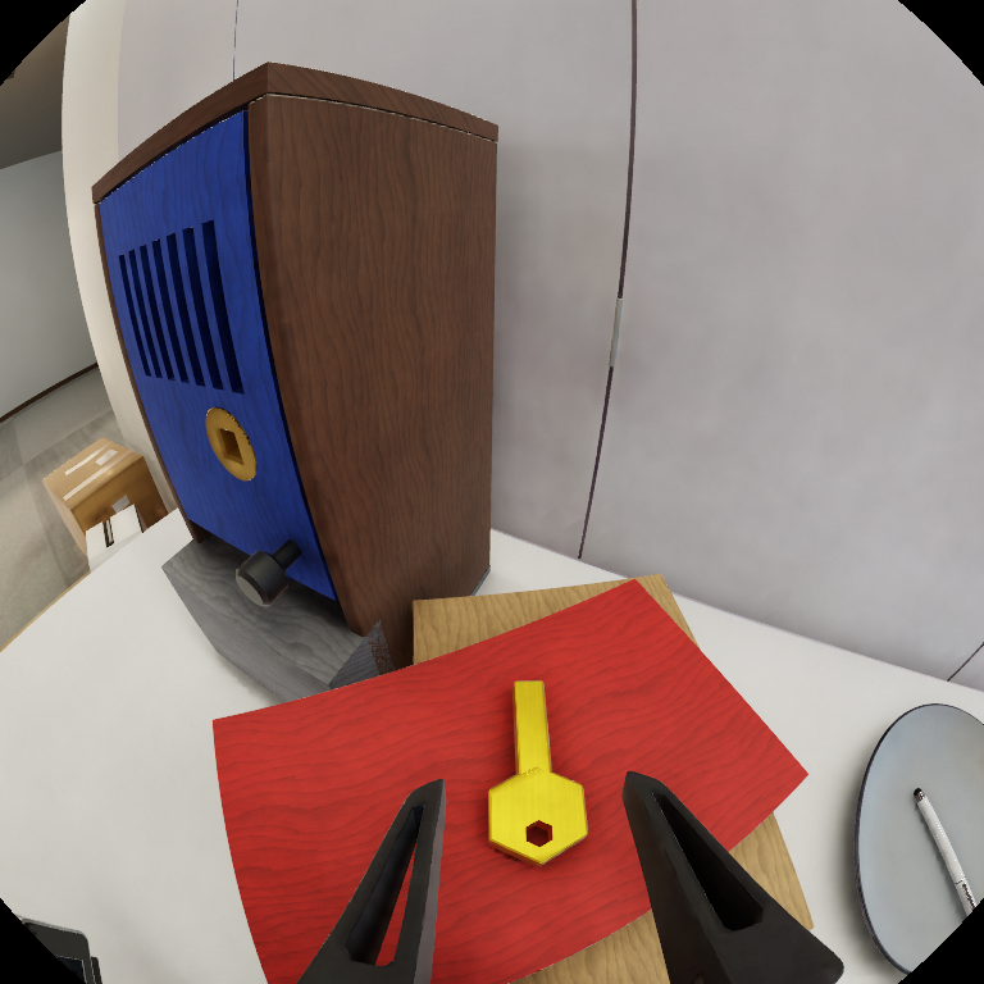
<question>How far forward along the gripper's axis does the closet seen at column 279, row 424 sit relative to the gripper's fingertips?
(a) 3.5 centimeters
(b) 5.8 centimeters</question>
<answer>(b)</answer>
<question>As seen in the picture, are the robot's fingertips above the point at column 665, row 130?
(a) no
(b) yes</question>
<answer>(a)</answer>
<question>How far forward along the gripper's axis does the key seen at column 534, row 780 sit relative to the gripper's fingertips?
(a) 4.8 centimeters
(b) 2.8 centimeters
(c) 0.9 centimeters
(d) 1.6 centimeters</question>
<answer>(b)</answer>
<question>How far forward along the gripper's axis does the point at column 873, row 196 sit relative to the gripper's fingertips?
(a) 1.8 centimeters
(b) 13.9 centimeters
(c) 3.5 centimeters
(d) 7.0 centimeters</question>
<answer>(d)</answer>
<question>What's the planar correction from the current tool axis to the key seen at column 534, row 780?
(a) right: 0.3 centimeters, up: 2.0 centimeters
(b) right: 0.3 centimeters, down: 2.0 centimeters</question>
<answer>(b)</answer>
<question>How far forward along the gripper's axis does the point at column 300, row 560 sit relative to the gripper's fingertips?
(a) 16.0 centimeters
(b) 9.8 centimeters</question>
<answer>(b)</answer>
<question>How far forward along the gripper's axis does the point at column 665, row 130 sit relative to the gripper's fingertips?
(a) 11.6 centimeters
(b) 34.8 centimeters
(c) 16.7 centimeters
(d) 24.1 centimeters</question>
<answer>(a)</answer>
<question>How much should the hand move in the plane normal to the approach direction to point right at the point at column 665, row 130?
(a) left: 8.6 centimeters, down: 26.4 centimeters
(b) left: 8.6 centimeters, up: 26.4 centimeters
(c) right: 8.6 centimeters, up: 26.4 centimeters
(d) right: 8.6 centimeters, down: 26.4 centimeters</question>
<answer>(c)</answer>
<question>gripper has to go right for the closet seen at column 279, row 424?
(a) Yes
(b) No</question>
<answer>(b)</answer>
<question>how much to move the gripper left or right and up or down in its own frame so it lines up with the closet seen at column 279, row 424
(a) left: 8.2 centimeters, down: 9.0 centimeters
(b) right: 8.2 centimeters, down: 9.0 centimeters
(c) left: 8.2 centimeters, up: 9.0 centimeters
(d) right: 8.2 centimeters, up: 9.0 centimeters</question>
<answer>(c)</answer>
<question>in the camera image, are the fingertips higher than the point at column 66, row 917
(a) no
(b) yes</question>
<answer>(b)</answer>
